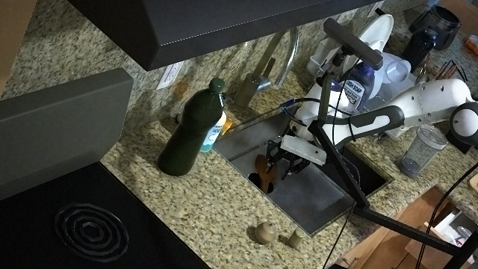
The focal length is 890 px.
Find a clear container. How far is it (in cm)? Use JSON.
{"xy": [422, 148], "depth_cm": 276.7}
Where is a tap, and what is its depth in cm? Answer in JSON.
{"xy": [243, 96], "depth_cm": 267.2}
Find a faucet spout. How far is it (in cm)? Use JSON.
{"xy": [273, 41], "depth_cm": 257.4}
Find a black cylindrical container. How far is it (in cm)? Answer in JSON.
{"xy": [423, 38], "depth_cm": 323.3}
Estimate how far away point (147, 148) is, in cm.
234.3
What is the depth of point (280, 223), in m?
2.349
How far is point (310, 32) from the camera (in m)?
2.932
